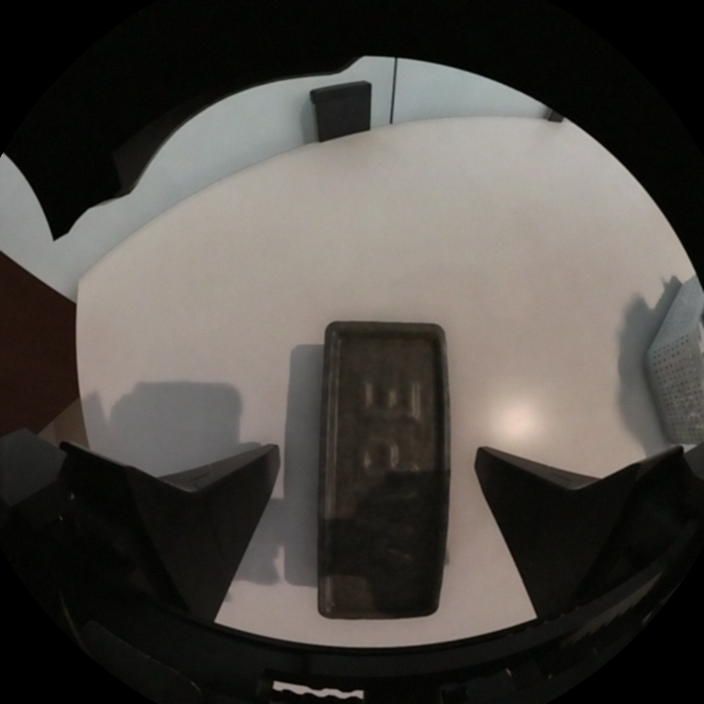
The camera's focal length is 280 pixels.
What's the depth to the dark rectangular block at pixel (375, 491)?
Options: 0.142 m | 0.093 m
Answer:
0.093 m
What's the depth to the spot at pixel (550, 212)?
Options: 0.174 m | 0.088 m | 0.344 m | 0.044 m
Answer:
0.174 m
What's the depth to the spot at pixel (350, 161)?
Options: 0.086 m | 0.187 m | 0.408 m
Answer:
0.187 m
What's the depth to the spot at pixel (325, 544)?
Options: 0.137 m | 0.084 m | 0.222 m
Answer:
0.084 m
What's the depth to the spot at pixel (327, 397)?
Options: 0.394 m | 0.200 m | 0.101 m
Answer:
0.101 m
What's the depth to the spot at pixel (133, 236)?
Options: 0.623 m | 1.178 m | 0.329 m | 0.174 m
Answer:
0.174 m
